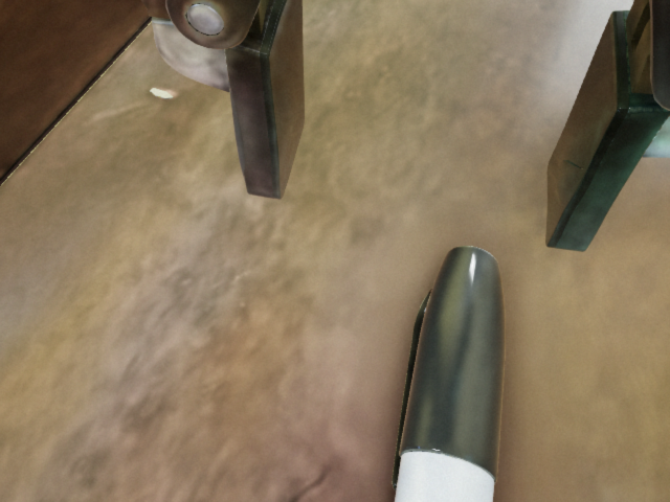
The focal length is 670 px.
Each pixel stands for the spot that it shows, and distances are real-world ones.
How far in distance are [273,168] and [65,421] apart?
7.7 cm

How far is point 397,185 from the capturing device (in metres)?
0.187

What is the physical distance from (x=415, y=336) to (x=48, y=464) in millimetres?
85

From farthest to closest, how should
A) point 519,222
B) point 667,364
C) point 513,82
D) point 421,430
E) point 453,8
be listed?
point 453,8 → point 513,82 → point 519,222 → point 667,364 → point 421,430

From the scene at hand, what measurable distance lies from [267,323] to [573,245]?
7.5 centimetres

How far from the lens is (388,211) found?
182 millimetres

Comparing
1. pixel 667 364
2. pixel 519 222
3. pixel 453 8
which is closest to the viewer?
pixel 667 364

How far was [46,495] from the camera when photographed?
5.51 inches

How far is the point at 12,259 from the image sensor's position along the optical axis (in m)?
0.173

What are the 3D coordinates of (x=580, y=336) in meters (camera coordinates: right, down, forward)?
(0.059, 0.020, 0.161)

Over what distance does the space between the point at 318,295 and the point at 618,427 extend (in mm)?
75

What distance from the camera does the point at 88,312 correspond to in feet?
0.539

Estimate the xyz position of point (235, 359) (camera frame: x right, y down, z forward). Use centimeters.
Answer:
(-2.3, 2.5, 15.7)

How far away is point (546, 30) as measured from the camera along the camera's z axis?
0.224m

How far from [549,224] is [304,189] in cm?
7.9

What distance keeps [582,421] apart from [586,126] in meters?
0.073

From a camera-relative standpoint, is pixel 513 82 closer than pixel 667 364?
No

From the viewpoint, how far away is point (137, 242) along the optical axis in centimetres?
17.6

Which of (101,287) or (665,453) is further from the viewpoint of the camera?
(101,287)

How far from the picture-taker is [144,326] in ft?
0.531

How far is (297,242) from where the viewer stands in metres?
0.176

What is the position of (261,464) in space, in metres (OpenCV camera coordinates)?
(-0.016, 0.046, 0.144)

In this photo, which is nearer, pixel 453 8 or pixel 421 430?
pixel 421 430
